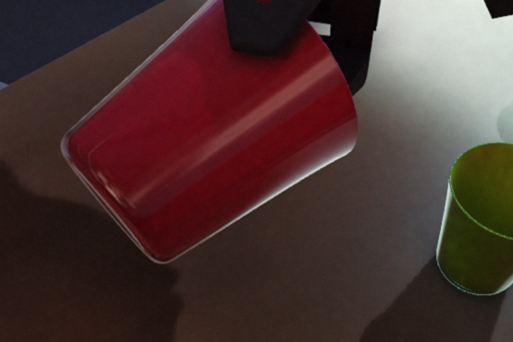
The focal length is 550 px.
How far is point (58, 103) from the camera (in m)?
0.476
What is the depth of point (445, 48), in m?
0.540
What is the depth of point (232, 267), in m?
0.379
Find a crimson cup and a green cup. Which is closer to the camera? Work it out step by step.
Crimson cup: at (236, 123), depth ≈ 16.7 cm
Green cup: at (508, 218), depth ≈ 37.7 cm
Compare the depths: 16.7 < 37.7
Closer: crimson cup
